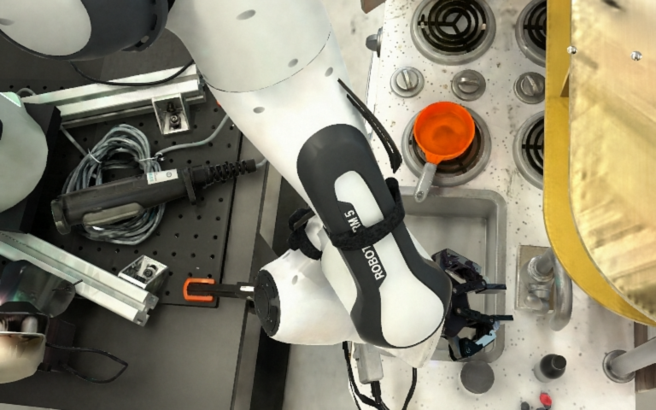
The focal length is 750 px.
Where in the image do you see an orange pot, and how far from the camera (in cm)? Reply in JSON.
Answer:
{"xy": [439, 132], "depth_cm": 112.4}

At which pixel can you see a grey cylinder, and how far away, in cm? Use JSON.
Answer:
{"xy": [475, 377], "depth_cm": 96.8}

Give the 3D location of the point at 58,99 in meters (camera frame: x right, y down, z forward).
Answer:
(-0.360, -0.141, 1.000)

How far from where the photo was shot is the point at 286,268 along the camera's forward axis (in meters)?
0.751

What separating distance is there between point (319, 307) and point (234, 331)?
208 millimetres

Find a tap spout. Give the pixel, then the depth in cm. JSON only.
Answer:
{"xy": [562, 295], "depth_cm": 86.2}

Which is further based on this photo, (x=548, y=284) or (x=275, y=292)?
(x=548, y=284)

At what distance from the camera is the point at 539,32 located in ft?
3.806

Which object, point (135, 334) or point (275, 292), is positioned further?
point (135, 334)

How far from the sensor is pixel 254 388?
1.584 m

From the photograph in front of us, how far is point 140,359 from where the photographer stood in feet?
3.051

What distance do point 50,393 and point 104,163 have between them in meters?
0.296

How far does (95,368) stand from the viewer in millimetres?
933

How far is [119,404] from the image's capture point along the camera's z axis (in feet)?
3.003

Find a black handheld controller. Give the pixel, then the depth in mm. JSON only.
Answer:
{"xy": [77, 210], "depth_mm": 921}

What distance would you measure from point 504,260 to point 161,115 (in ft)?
1.707

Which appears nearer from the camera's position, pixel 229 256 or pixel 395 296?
pixel 395 296

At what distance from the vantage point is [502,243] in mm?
1078

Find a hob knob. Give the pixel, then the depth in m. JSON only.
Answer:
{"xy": [533, 84], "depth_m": 1.131}

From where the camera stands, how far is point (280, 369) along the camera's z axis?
1.590 meters

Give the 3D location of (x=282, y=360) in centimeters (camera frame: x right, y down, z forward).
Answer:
(-9.7, 33.0, 159.5)
